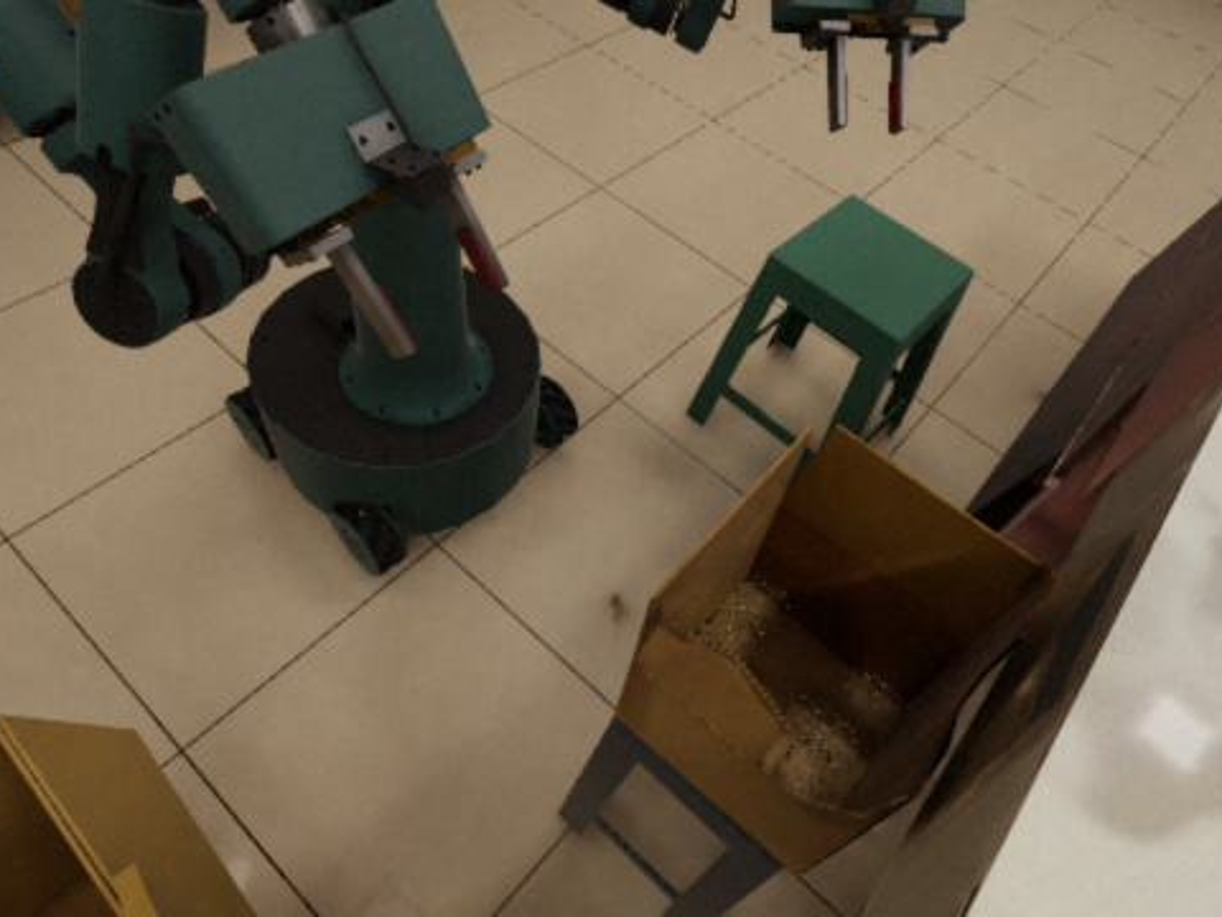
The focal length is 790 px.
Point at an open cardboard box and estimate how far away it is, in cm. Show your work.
Location: (933, 566)
Edge pixels: (713, 800), (928, 486)
Size in pixels = sqrt((928 - 713)**2 + (800 - 486)**2) = 381 px
Physical size ~ 35.3 cm
Distance = focal length * physical size / size in pixels = 790 * 35.3 / 381 = 73.2 cm
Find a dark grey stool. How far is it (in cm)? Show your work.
Location: (731, 877)
Edge pixels: (585, 767), (738, 903)
Size in pixels = sqrt((738 - 585)**2 + (903 - 767)**2) = 205 px
Physical size ~ 23.2 cm
Distance = focal length * physical size / size in pixels = 790 * 23.2 / 205 = 89.4 cm
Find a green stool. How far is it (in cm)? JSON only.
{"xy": [854, 245], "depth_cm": 138.6}
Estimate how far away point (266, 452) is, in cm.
142.6
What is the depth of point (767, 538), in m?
0.869
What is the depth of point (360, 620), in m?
1.347
